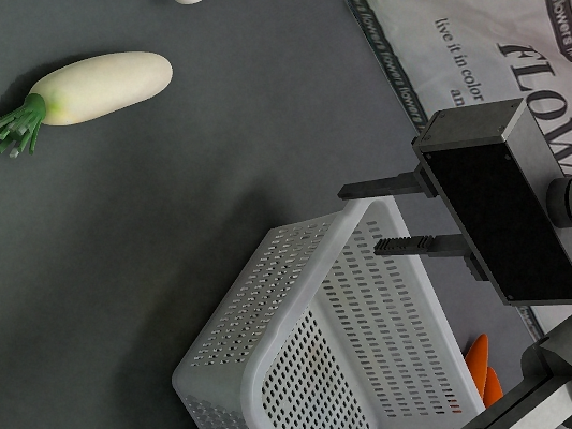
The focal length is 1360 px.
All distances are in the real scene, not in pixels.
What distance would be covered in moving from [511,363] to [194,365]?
0.585 meters

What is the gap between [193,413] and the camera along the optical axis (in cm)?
109.2

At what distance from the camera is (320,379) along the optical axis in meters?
1.249

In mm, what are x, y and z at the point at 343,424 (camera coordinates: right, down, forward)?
(55, 198, 1282)

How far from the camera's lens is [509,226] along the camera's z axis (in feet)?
3.207

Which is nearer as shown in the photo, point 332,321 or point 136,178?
point 136,178

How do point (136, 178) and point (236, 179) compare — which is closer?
point (136, 178)

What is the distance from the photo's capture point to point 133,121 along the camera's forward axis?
104.1 cm

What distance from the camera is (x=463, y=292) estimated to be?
4.859ft

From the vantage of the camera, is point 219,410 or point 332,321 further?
point 332,321

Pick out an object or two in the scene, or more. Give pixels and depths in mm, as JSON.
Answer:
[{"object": "white radish", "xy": [69, 101], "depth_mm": 931}, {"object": "white plastic basket", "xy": [213, 405], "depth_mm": 1056}]

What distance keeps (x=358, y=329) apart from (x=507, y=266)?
26.8 centimetres

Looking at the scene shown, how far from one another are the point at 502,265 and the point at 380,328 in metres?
0.251

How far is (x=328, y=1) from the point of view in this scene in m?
1.258

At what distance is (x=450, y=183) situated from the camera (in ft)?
3.205

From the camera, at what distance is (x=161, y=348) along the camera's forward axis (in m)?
1.071

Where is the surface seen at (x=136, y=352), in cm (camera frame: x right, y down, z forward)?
(-11.5, 10.6, 104.8)

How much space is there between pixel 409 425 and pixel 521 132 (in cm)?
46.3
